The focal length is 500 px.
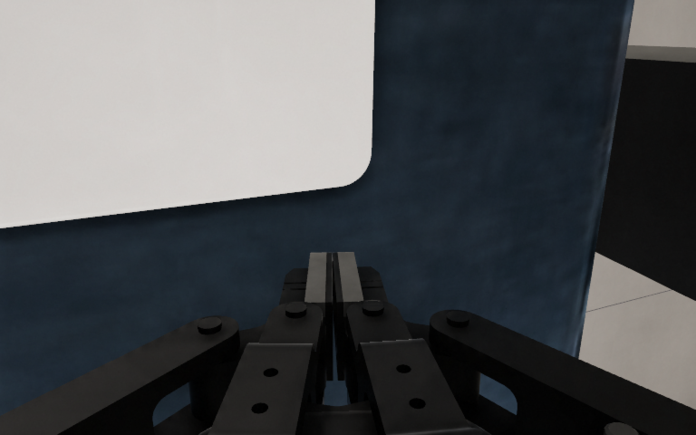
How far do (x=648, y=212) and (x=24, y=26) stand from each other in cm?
35.1

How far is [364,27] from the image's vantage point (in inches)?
5.97

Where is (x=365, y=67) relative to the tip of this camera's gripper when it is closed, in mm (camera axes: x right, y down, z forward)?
(10, -69, 4)

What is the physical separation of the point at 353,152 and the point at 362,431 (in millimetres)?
102

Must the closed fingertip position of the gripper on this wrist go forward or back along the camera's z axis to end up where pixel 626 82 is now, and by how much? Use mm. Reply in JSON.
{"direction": "forward", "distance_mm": 180}

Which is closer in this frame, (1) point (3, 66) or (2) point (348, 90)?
(1) point (3, 66)

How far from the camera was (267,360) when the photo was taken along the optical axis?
0.09 m

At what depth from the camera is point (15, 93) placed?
12.4 cm

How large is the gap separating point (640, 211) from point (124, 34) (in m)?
0.33

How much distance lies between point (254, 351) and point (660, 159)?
321 mm

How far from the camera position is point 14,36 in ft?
0.40

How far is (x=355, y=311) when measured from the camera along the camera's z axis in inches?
4.48

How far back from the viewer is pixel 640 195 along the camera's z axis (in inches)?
13.23

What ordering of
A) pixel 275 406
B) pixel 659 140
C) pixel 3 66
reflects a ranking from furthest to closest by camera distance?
pixel 659 140, pixel 3 66, pixel 275 406

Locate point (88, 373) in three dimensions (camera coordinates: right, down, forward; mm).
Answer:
(-47, 29, 91)

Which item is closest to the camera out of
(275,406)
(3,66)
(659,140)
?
(275,406)

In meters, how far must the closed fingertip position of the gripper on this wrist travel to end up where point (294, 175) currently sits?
0.04

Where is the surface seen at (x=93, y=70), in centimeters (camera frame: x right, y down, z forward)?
(-6.5, -3.8, 12.9)

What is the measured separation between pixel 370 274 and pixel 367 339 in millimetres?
45

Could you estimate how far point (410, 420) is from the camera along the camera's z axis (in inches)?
2.81

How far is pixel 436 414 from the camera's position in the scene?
7.3cm

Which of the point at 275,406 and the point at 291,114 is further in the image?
the point at 291,114

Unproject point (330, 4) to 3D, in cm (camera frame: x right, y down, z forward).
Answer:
(-0.5, -6.2, 14.5)

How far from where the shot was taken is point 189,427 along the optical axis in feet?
0.35

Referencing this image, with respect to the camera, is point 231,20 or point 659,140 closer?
point 231,20

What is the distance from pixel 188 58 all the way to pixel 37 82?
0.04 m

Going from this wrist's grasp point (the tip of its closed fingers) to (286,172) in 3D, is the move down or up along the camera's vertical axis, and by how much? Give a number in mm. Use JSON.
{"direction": "up", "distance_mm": 36}
